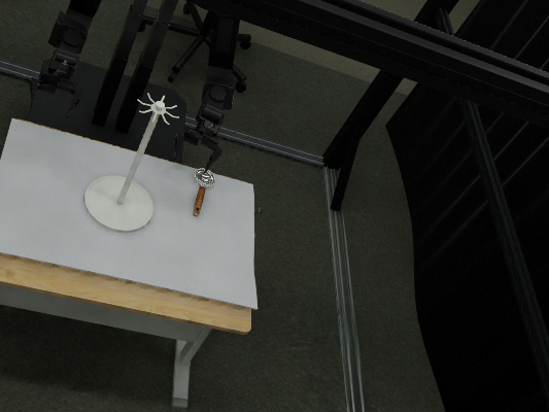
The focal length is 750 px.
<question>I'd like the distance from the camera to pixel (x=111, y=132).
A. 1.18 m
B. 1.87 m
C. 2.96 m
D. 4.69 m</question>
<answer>C. 2.96 m</answer>
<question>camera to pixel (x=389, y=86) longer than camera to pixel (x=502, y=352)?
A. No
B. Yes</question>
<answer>B. Yes</answer>
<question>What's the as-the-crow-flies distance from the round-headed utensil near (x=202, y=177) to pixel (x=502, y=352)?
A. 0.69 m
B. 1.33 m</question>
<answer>B. 1.33 m</answer>
